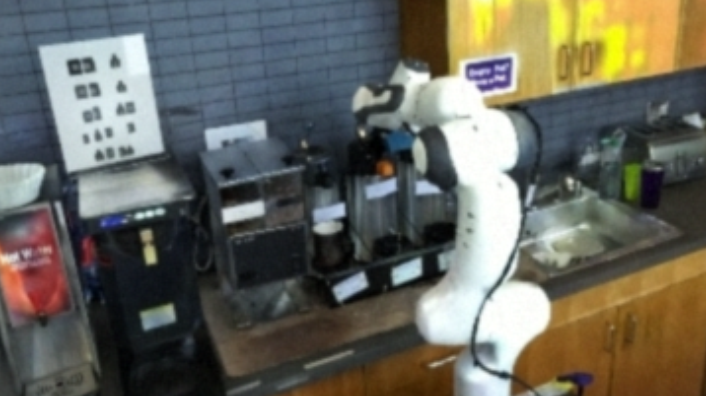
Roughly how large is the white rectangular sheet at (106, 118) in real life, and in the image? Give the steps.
Physical size ≈ 29.8 cm
Edges: (90, 39), (117, 169)
Size in pixels = sqrt((117 - 90)^2 + (169 - 39)^2) = 133 px
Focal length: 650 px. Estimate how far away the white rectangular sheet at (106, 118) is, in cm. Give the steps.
Depth = focal length * physical size / size in pixels = 650 * 29.8 / 133 = 145.6 cm
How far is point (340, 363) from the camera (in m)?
1.571
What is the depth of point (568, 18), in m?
1.953
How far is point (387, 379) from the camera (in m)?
1.683
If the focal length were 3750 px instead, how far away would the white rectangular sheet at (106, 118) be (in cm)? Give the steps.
Depth = focal length * physical size / size in pixels = 3750 * 29.8 / 133 = 840.2 cm
